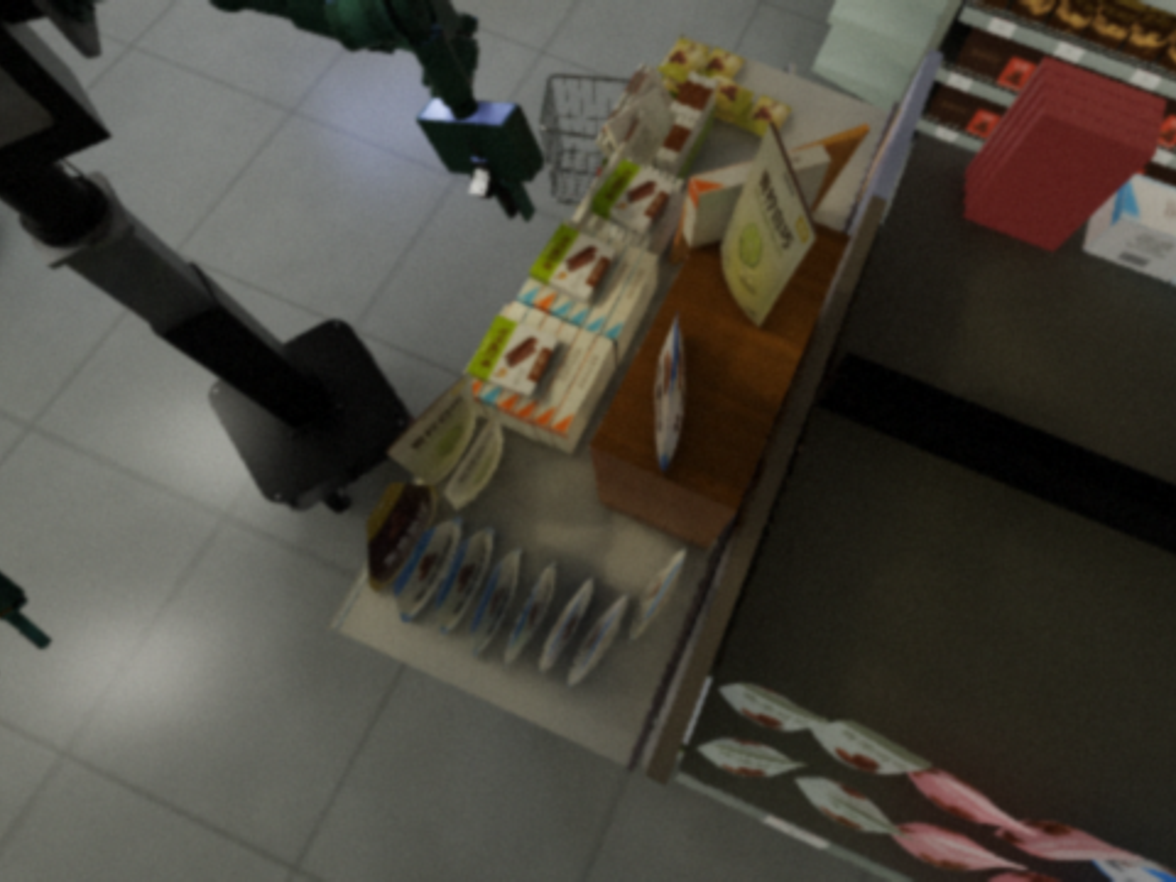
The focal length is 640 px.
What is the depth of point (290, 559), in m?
2.158
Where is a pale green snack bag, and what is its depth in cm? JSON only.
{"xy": [785, 236], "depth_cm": 62.9}
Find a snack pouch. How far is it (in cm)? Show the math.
Pixel: (461, 564)
Edges: (438, 626), (488, 527)
Size in the image = √((488 − 438)² + (626 − 527)²) = 111 px
Real size ≈ 14.6 cm
Distance = focal length × real size ÷ size in the image = 640 × 14.6 ÷ 111 = 84.2 cm
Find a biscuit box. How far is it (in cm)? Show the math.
Pixel: (603, 361)
Edges: (556, 448), (611, 340)
Size in the image = √((611 − 556)² + (448 − 340)²) = 121 px
Real size ≈ 18.5 cm
Distance = focal length × real size ÷ size in the image = 640 × 18.5 ÷ 121 = 97.9 cm
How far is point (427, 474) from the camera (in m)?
0.925
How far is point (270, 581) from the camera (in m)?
2.131
